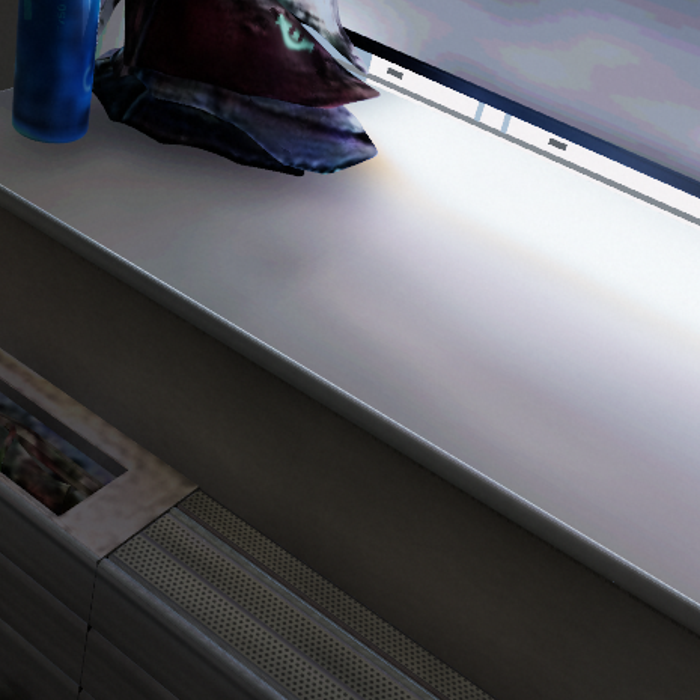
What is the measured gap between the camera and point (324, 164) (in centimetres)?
102.2

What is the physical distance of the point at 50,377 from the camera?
99.0cm

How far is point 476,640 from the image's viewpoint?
823 millimetres

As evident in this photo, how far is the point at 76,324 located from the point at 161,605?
10.44 inches

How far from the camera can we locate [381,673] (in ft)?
2.645

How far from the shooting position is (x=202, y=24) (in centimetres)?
94.2

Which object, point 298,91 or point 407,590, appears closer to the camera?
point 407,590

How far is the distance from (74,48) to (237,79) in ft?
0.476

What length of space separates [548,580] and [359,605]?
6.26 inches

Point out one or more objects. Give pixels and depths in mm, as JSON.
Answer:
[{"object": "blue cylindrical container", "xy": [50, 56], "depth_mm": 935}]

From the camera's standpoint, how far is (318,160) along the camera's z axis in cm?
102.2

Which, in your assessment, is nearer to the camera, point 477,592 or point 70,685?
point 477,592

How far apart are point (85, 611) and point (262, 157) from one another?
43.3 centimetres

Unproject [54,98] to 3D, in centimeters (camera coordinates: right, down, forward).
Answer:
(-26.4, -22.5, 95.9)

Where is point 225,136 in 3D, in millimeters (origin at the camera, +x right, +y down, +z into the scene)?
(-117, -200, 1015)

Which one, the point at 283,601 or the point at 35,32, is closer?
the point at 283,601

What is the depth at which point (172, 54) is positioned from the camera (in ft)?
3.162

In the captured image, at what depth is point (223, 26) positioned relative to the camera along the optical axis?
3.079 ft
